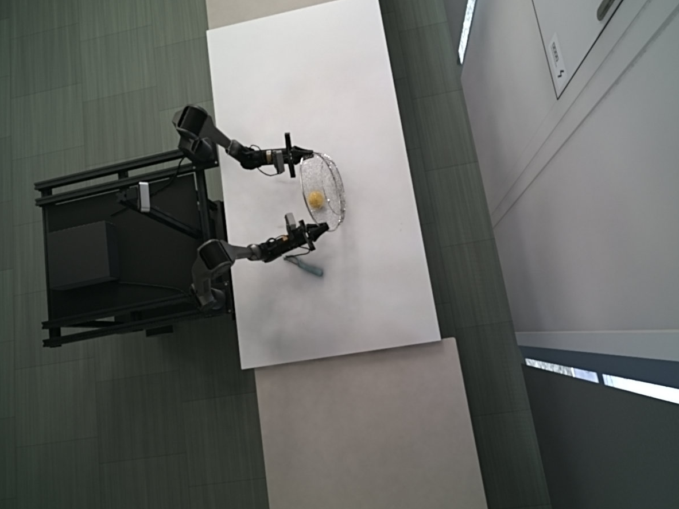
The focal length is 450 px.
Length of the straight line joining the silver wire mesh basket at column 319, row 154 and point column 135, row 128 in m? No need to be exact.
about 1.7 m

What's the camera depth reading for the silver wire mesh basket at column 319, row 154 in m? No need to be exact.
about 1.6 m

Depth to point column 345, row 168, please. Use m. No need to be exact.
about 1.8 m

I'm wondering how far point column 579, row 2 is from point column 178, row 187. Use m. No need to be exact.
about 1.5 m

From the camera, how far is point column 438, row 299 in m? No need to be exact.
about 2.4 m

